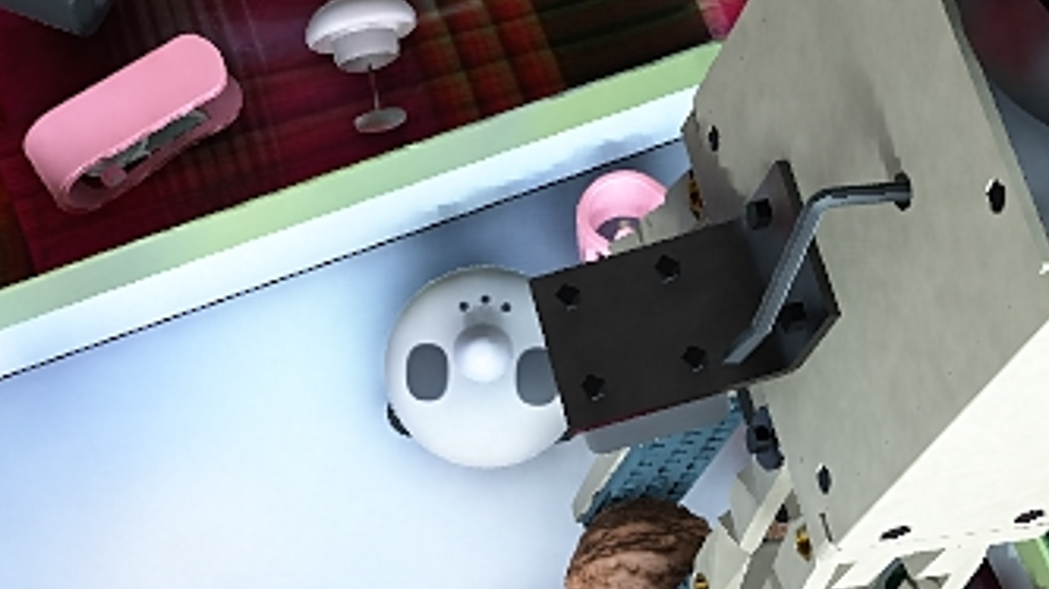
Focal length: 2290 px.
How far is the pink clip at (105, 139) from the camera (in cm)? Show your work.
True size ≈ 5.0 cm
Edge pixels: (41, 178), (226, 67)
Size in the image = √((226 - 41)² + (178 - 67)²) = 216 px
Depth = focal length × true size / size in the image = 2290 × 5.0 / 216 = 53.0 cm
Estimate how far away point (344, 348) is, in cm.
52.3
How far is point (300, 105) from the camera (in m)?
0.55
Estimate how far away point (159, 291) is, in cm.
51.8
